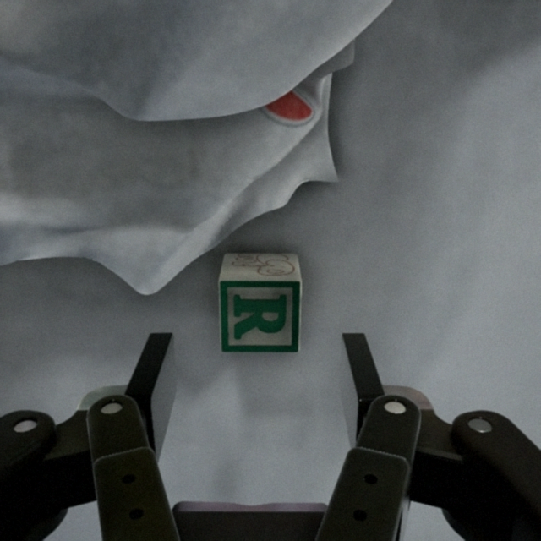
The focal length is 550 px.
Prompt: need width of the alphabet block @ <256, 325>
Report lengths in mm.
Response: About 30 mm across.

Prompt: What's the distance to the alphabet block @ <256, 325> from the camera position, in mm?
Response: Somewhere near 203 mm.

